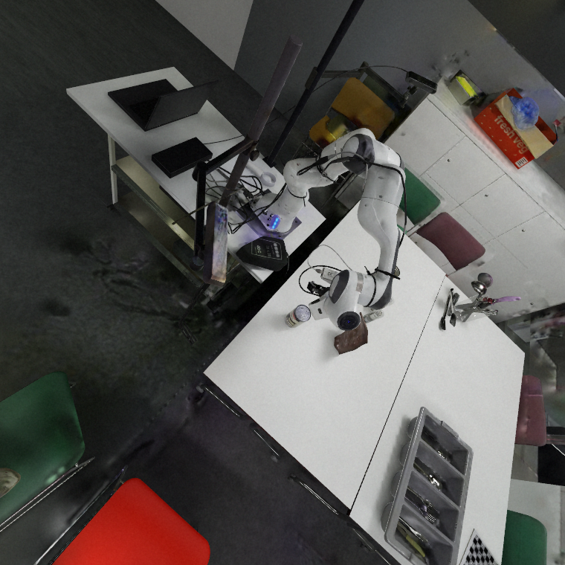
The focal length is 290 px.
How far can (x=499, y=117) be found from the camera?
2029 mm

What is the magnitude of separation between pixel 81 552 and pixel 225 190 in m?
1.302

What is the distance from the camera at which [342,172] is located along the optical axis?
3.448 feet

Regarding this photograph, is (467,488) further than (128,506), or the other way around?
(467,488)

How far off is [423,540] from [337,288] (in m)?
1.099

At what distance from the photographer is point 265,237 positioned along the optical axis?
4.362ft

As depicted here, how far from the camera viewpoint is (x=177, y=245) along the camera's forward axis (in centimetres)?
176.8

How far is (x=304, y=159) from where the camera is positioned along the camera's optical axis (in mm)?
1122

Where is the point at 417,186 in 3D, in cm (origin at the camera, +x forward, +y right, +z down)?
(226.2, 103.6, -74.5)

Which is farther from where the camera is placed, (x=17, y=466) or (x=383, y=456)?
(x=383, y=456)

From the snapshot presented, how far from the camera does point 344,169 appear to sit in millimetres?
1025

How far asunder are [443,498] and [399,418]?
312 mm

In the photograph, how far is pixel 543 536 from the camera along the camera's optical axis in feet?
4.537

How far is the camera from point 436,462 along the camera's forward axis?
1267mm

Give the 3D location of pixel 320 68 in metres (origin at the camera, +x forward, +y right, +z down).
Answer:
(1.204, 0.155, -0.878)

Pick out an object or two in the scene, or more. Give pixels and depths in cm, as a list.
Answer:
- red chair (128, 522): 103.6 cm
- grey cutlery tray (454, 487): 124.4 cm
- green chair (30, 436): 100.5 cm
- open laptop (155, 110): 124.6 cm
- carton (504, 119): 201.5 cm
- plum chair (447, 232): 228.9 cm

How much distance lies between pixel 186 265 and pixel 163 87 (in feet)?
3.147

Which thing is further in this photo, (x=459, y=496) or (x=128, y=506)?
(x=459, y=496)
